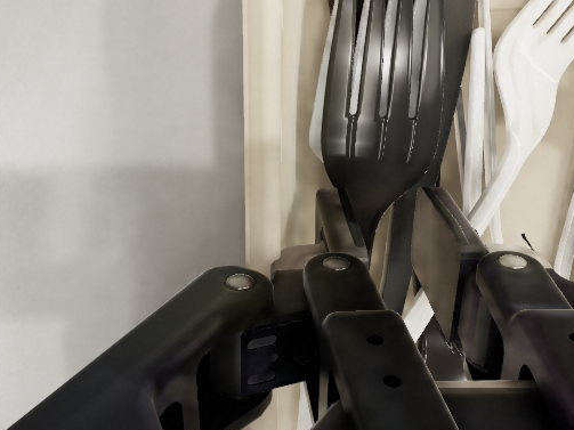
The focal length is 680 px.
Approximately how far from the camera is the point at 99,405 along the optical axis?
90mm

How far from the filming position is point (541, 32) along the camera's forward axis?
7.10 inches

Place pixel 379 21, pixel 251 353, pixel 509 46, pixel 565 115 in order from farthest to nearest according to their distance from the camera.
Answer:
1. pixel 565 115
2. pixel 509 46
3. pixel 379 21
4. pixel 251 353

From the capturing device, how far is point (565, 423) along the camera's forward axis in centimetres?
8.9

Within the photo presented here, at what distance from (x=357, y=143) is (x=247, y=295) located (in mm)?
58

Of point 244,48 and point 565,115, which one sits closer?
point 244,48

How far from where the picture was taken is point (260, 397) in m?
0.126

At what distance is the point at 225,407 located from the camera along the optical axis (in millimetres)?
124

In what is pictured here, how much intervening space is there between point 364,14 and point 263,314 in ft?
0.260

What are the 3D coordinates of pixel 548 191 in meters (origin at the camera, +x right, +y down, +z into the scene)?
(0.080, -0.007, 0.213)

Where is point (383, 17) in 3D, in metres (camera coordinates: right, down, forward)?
(0.022, -0.045, 0.154)

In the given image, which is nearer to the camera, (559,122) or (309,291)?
(309,291)

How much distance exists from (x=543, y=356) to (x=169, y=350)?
5.4 centimetres

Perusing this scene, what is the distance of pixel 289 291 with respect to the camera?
12.9 centimetres

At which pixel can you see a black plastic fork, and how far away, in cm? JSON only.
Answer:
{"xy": [361, 142], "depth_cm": 15.9}

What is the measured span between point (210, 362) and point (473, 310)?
51mm

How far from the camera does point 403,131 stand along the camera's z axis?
0.158 m

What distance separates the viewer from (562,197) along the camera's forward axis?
0.706 feet
